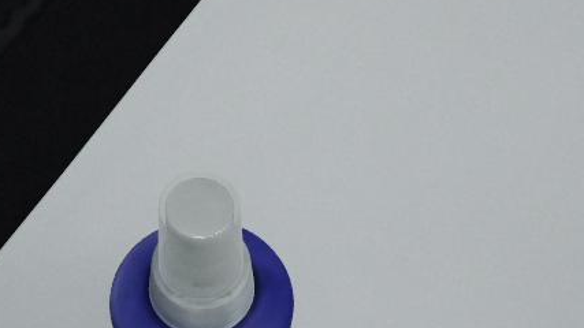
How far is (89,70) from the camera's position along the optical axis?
5.443 ft

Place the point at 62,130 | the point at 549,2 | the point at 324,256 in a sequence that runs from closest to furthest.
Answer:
the point at 324,256 → the point at 549,2 → the point at 62,130

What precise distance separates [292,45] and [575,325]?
0.148 metres

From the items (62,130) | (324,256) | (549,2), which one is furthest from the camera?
(62,130)

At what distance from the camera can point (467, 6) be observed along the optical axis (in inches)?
34.01

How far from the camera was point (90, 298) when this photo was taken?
0.802 meters

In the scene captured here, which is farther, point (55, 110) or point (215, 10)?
point (55, 110)

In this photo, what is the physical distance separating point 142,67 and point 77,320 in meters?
0.873

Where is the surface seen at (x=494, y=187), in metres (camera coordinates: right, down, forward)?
(0.072, 0.008, 0.827)

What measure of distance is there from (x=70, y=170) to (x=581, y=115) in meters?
0.185

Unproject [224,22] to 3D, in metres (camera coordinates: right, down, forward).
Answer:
(-0.025, -0.052, 0.858)

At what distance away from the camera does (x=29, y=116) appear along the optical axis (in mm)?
1639

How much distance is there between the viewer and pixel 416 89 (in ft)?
2.775

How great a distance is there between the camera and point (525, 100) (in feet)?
2.771

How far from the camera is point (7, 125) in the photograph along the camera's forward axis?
1635mm

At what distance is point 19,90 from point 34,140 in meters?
0.042

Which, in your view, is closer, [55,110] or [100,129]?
[100,129]

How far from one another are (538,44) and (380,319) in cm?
12.7

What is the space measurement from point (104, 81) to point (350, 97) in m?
0.827

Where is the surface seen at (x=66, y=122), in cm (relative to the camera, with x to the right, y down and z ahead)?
(-15.8, -2.9, 163.8)

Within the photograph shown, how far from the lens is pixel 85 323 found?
0.797 meters

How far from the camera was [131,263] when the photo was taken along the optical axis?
0.653 meters

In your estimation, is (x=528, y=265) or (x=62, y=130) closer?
(x=528, y=265)
